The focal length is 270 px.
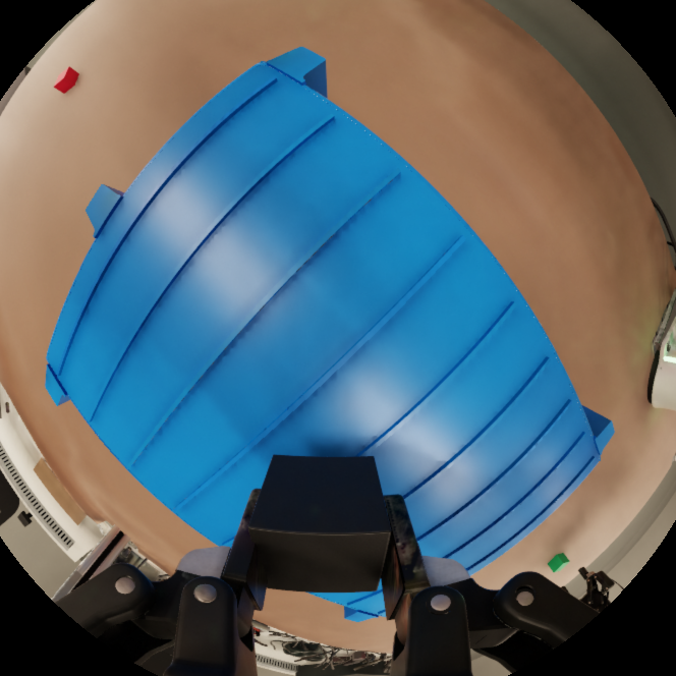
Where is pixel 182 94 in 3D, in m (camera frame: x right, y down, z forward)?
(-0.191, -0.294, 0.199)

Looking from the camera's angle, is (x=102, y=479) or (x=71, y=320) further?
(x=102, y=479)

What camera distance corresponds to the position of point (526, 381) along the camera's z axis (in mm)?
105

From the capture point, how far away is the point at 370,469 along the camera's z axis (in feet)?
0.266

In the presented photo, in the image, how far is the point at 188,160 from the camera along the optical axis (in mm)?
86

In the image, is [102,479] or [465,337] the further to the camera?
[102,479]

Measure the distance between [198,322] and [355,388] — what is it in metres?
0.067

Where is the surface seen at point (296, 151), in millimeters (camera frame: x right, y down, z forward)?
(-16, -71, 87)

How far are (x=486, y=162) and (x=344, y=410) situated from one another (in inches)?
11.51

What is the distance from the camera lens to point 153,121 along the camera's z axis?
205 millimetres

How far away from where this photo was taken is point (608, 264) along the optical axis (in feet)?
0.793

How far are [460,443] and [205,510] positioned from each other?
0.135 metres

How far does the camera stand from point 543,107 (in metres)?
0.201

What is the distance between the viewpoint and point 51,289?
0.240 meters

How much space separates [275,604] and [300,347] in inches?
23.41

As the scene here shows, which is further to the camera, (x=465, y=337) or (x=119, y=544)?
(x=119, y=544)

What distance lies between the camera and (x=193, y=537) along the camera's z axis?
31.2cm

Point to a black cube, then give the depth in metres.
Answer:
(300, 510), 0.062 metres

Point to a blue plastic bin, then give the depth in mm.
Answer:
[200,319], 99 mm
